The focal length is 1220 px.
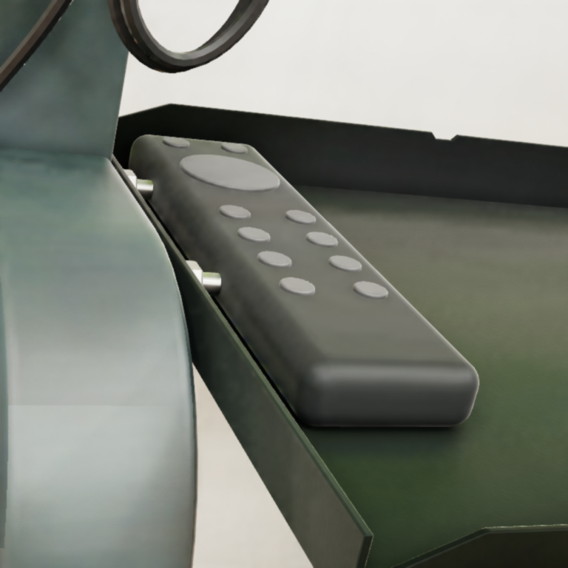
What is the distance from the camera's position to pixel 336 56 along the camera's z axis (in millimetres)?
479

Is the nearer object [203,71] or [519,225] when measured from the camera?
[519,225]

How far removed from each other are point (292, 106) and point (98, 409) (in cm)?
26.8

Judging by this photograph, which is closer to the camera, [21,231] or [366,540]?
[366,540]

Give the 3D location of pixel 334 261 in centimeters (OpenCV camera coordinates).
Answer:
(1.2, -0.5, 28.5)

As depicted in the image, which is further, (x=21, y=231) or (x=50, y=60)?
(x=50, y=60)

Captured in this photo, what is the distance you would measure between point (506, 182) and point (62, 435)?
231mm

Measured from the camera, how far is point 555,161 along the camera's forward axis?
1.383 feet

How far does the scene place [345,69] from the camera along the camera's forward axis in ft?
1.583

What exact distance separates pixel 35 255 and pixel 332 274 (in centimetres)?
6.9

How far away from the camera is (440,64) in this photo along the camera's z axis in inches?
19.49

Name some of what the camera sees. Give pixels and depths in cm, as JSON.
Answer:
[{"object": "remote", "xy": [313, 321], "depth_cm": 25.1}]

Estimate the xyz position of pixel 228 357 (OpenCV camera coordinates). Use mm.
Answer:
(-11, 14, 239)

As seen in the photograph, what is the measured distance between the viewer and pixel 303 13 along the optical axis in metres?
0.468

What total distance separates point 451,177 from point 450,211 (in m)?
0.017

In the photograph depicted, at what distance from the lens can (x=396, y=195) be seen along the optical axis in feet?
1.321

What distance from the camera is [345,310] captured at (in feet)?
0.854

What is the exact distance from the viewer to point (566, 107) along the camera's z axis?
1.713ft
